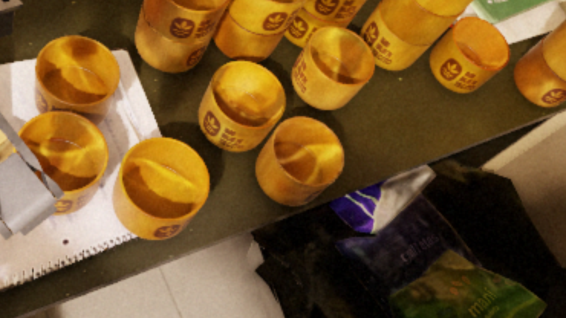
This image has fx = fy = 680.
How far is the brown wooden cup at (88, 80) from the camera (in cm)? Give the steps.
Actual size ≈ 8.2 cm
Endpoints: (35, 70), (117, 86)
Apparent size = √((117 - 35)² + (86 - 70)²) = 84 px
Depth = focal length · actual size / apparent size = 680 · 8.2 / 84 = 66.4 cm
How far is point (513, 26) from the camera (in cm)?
98.3
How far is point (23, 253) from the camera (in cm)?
63.8
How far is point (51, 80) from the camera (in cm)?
71.0
